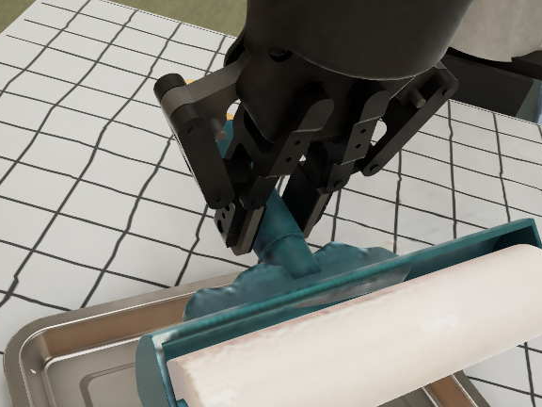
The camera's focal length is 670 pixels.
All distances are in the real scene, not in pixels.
the point at 311,272 distance from the point at 407,317: 4.9 cm.
line length the point at 329,311 to the point at 140,345: 7.8 cm.
viewer distance to the point at 349,350: 26.2 cm.
camera range to the point at 329,311: 27.9 cm.
sensor-to-point at 311,272 distance: 30.7 cm.
